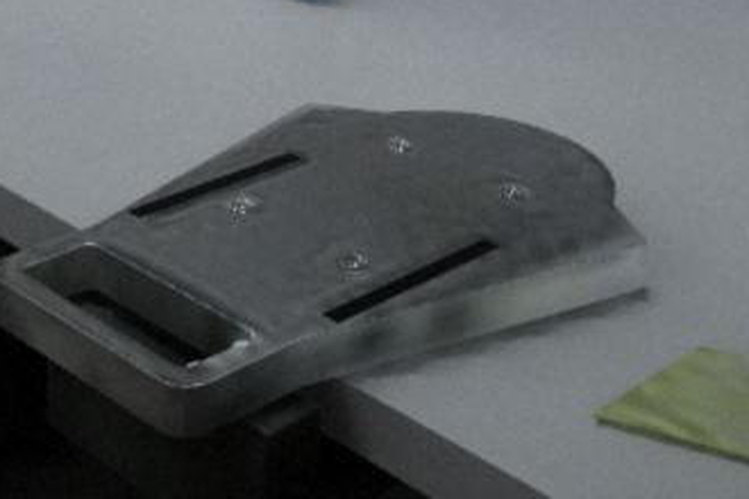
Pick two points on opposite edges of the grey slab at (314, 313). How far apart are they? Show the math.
Actual size ≈ 26.3 cm
Edge pixels: (70, 438), (605, 165)
Apparent size = √((605 - 70)² + (438 - 165)²) = 601 px
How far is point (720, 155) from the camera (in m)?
0.789
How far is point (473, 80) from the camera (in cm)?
87.4
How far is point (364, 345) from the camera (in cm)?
58.3
